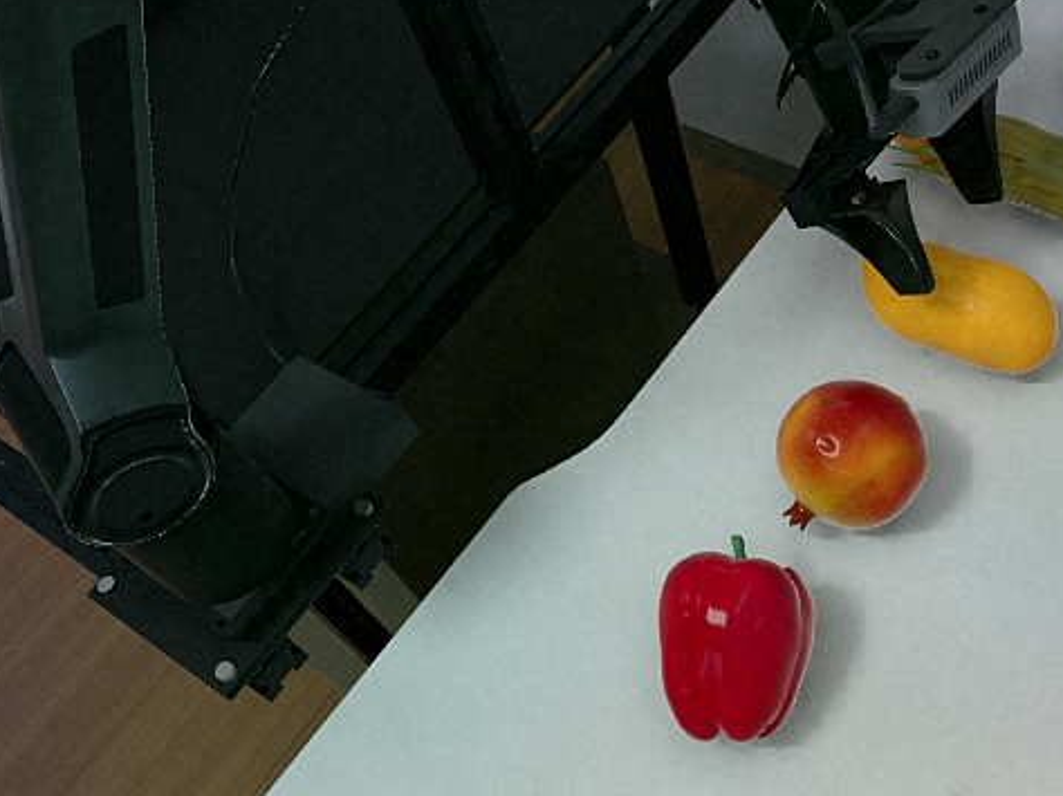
Operator: Which is closer to where the photo was taken from, the red fruit at (839, 442) or the corn cob at (1028, 169)?
Robot: red fruit
Operator: Quick check: width of the red bell pepper at (747, 671)? (Unit: inches) Number only.
Robot: 2.9
Operator: The red fruit at (839, 442): how wide? (Unit: inches) Number only.
Robot: 3.0
